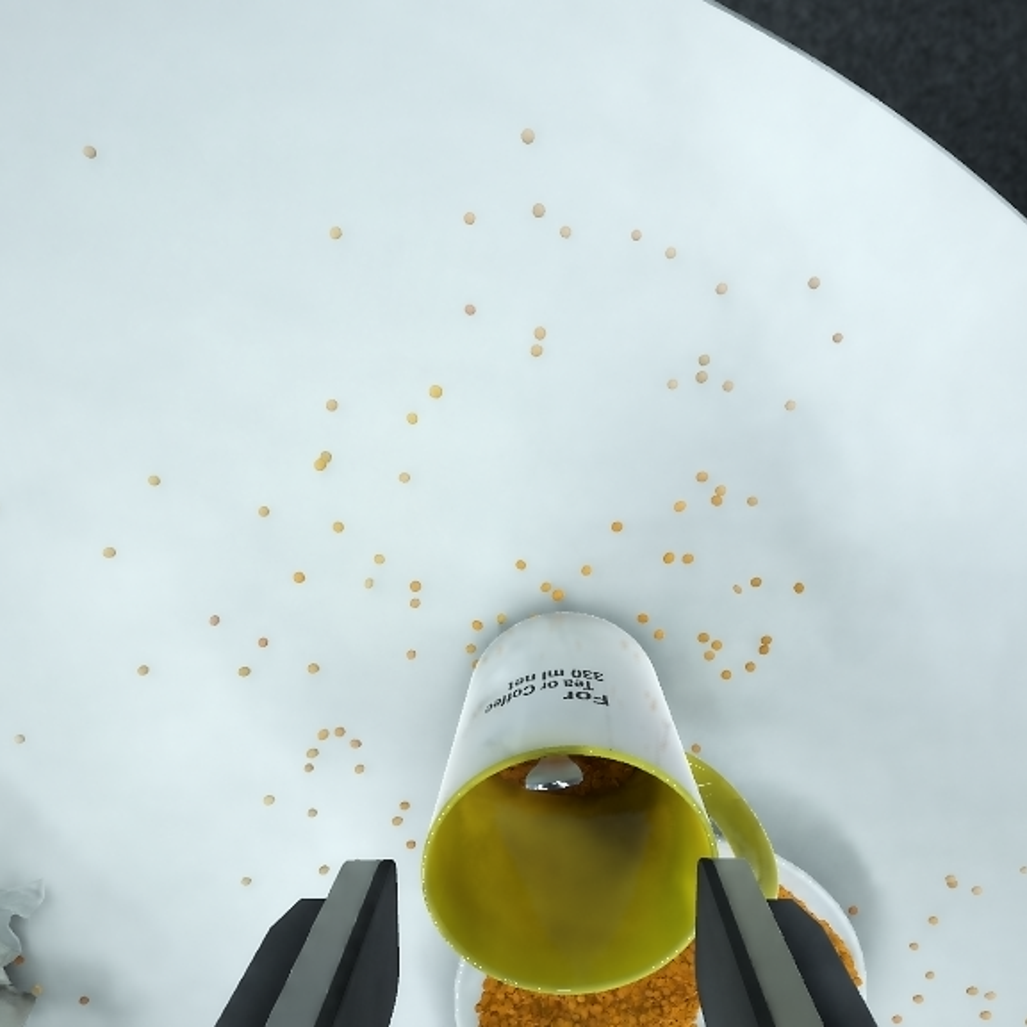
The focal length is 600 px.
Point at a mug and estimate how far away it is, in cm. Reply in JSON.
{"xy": [487, 879], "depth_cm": 20.0}
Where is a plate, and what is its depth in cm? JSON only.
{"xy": [846, 933], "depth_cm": 26.9}
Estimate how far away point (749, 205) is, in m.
0.215
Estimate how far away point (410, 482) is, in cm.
23.9
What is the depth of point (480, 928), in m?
0.183
